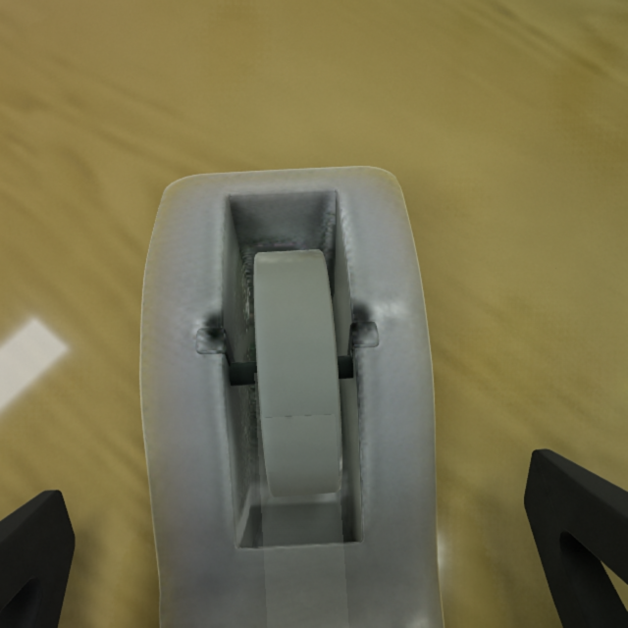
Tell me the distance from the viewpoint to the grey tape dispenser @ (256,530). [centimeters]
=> The z-distance from the camera to the grey tape dispenser @ (256,530) is 12.6cm.
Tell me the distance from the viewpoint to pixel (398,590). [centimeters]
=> The z-distance from the camera to pixel (398,590) is 10.6cm.
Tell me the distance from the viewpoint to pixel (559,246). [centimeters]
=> The z-distance from the camera to pixel (559,246) is 16.9cm.
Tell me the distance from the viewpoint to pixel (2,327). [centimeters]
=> The z-distance from the camera to pixel (2,327) is 15.7cm.
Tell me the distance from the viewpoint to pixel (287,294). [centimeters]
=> The z-distance from the camera to pixel (287,294) is 9.0cm.
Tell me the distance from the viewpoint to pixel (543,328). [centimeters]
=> The z-distance from the camera to pixel (543,328) is 15.7cm.
